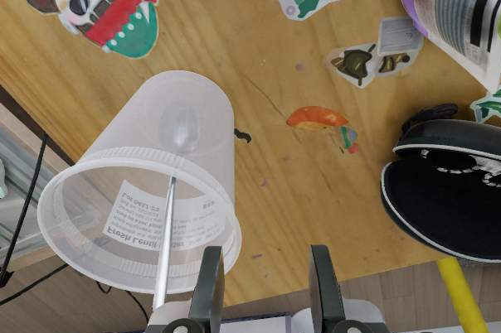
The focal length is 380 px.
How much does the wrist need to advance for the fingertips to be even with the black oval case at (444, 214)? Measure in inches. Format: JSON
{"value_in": 7.5}
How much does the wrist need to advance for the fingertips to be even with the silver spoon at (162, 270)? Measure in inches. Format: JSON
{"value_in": 3.2}
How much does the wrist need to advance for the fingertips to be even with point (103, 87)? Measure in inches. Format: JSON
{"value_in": 7.5}
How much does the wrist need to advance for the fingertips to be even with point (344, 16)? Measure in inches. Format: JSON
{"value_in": 6.8}
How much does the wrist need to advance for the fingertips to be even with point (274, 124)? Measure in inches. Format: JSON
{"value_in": 7.7}
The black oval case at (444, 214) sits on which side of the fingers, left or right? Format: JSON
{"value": "right"}
